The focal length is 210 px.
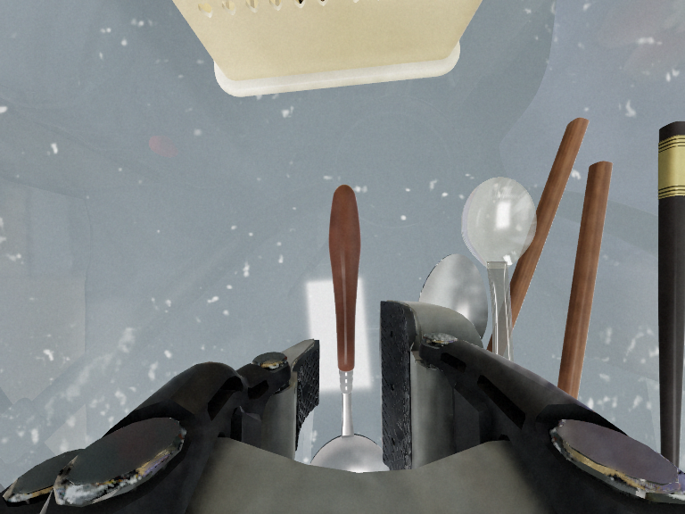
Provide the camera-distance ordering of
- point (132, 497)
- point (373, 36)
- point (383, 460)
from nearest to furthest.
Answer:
point (132, 497)
point (383, 460)
point (373, 36)

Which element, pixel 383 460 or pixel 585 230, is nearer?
pixel 383 460

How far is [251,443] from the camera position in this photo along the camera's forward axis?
1.39 inches

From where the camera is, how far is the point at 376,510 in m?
0.02

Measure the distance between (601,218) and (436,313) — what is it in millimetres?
122

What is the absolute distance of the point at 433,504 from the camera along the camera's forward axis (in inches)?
0.81

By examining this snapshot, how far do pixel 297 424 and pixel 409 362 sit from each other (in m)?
0.04

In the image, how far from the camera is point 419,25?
0.322ft

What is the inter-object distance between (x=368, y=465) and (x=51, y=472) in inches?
4.81

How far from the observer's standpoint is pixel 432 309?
6.7cm

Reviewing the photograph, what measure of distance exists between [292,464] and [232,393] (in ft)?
0.04

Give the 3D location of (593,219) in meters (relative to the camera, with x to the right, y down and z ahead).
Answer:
(0.131, -0.019, 0.111)

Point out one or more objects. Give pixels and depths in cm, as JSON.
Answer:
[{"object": "clear grey plastic spoon", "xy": [509, 211], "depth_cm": 11.3}, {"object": "brown handled steel spoon", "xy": [331, 455], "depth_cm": 10.7}, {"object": "brown wooden chopstick", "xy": [577, 305], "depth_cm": 11.0}]

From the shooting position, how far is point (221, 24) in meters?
0.09

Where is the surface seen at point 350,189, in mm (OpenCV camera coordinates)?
(4, -34, 108)

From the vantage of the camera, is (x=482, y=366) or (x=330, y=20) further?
(x=330, y=20)

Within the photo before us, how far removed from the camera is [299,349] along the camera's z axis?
0.262ft

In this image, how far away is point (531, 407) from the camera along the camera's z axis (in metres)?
0.03
